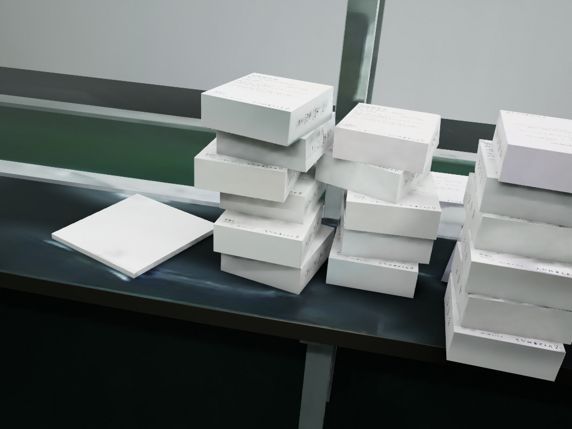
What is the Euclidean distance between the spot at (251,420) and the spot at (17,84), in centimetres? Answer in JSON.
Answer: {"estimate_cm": 111.5}
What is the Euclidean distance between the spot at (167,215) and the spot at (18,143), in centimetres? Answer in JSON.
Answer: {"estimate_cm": 46.1}
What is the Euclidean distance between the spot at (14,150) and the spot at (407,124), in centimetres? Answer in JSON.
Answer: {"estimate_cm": 80.1}
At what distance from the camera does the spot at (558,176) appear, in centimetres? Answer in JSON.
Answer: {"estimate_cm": 59.9}
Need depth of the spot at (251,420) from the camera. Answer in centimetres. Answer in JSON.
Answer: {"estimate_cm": 155.7}
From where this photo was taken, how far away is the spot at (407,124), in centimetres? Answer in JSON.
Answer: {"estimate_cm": 77.5}
